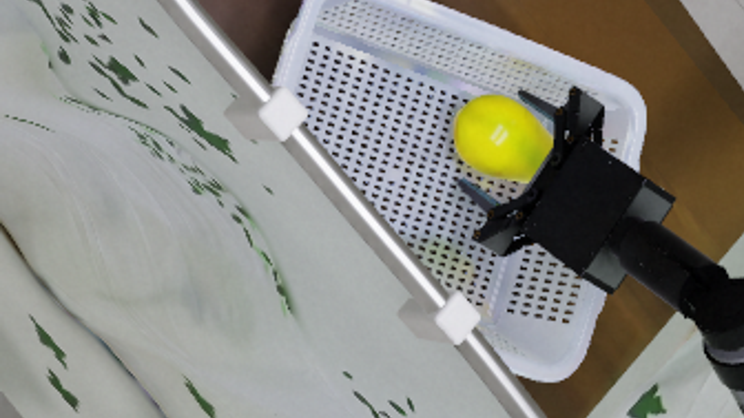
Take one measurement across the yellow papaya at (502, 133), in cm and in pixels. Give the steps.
Real span ≈ 6.7 cm
Opposite edges: (478, 170), (522, 104)
Span in pixels = √((522 − 478)² + (170 − 104)²) = 79 px
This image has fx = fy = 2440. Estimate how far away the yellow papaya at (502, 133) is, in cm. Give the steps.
Distance from the camera = focal length × real span / span in pixels = 2440 × 6.7 / 79 = 206.9 cm
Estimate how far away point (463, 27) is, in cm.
198.3
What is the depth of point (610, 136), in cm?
208.8
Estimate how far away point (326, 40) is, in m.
2.021
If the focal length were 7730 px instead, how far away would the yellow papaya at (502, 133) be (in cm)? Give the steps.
Distance from the camera = focal length × real span / span in pixels = 7730 × 6.7 / 79 = 655.6 cm
